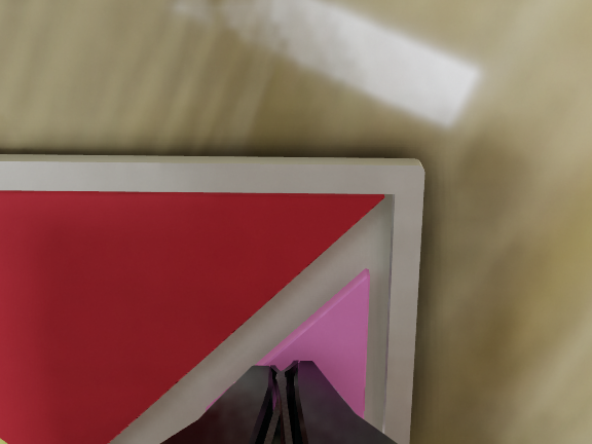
From where the picture was taken, the spot at pixel (2, 399) is about 133 millimetres away.
Looking through the camera, the spot at pixel (363, 117) is about 120 millimetres away.
The range from the camera to the spot at pixel (585, 72) is 117 millimetres.
The distance between the lens and the spot at pixel (441, 242) is 128 millimetres.
Measured point to point, the spot at pixel (441, 242) and the spot at pixel (363, 117) are 26 millimetres apart.
The camera is separated from the spot at pixel (88, 274) by 124 millimetres.
